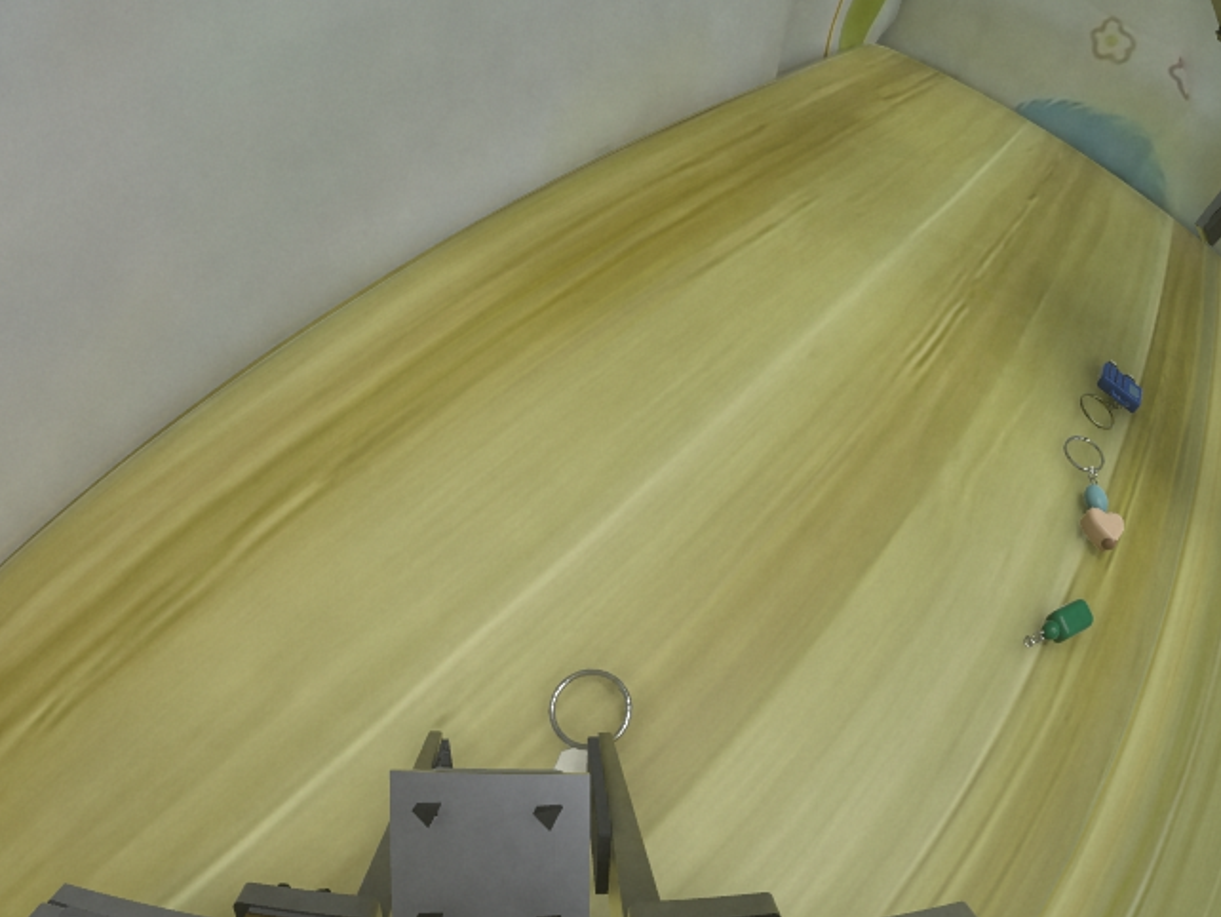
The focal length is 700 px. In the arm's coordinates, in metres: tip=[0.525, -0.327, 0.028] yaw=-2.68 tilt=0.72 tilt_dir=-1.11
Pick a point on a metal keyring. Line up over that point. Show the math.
Metal keyring: at (577, 760)
Spot straight below the gripper: (522, 775)
Error right in the image: about 0.017 m
Error up in the image: about 0.005 m
Image right, in the arm's axes = (cos(yaw), sin(yaw)) = (cos(-2.68), sin(-2.68)) = (-0.895, -0.445)
Image up, in the arm's axes = (-sin(yaw), cos(yaw)) = (0.445, -0.895)
Move = error right * image right + error up * image up = 0.017 * (-0.895, -0.445) + 0.005 * (0.445, -0.895) = (-0.013, -0.012) m
Goal = tip + move = (0.525, -0.327) + (-0.013, -0.012) = (0.512, -0.339) m
Length of the move = sqrt((-0.013)^2 + (-0.012)^2) = 0.018 m
Lined up already (within 0.02 m)? 0.018 < 0.02, so yes
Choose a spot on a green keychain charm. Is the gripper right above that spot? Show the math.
Green keychain charm: at (1065, 628)
Spot straight below the gripper: (522, 775)
Error right in the image: about 0.211 m
Error up in the image: about 0.037 m
Image right, in the arm's axes = (cos(yaw), sin(yaw)) = (cos(-2.68), sin(-2.68)) = (-0.895, -0.445)
Image up, in the arm's axes = (-sin(yaw), cos(yaw)) = (0.445, -0.895)
Move = error right * image right + error up * image up = 0.211 * (-0.895, -0.445) + 0.037 * (0.445, -0.895) = (-0.172, -0.127) m
Goal = tip + move = (0.525, -0.327) + (-0.172, -0.127) = (0.353, -0.454) m
Length of the move = sqrt((-0.172)^2 + (-0.127)^2) = 0.214 m
Lined up (within 0.02 m)? 0.214 >= 0.02, so no
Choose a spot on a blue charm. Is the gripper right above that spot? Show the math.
Blue charm: at (1123, 387)
Spot straight below the gripper: (522, 775)
Error right in the image: about 0.322 m
Error up in the image: about 0.169 m
Image right, in the arm's axes = (cos(yaw), sin(yaw)) = (cos(-2.68), sin(-2.68)) = (-0.895, -0.445)
Image up, in the arm's axes = (-sin(yaw), cos(yaw)) = (0.445, -0.895)
Move = error right * image right + error up * image up = 0.322 * (-0.895, -0.445) + 0.169 * (0.445, -0.895) = (-0.213, -0.295) m
Goal = tip + move = (0.525, -0.327) + (-0.213, -0.295) = (0.312, -0.622) m
Length of the move = sqrt((-0.213)^2 + (-0.295)^2) = 0.364 m
Lined up (within 0.02 m)? 0.364 >= 0.02, so no
